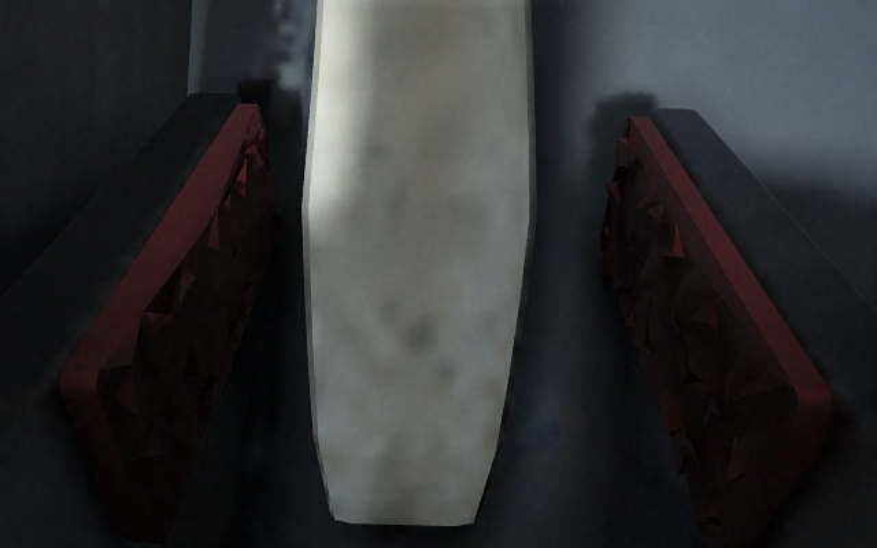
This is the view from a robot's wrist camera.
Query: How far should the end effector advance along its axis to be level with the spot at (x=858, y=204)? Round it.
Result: 1 centimeter in the pointing direction.
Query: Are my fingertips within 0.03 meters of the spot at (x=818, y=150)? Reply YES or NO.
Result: NO.
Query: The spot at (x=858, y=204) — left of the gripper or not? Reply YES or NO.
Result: NO.
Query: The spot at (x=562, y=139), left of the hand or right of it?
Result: Hmm, right.
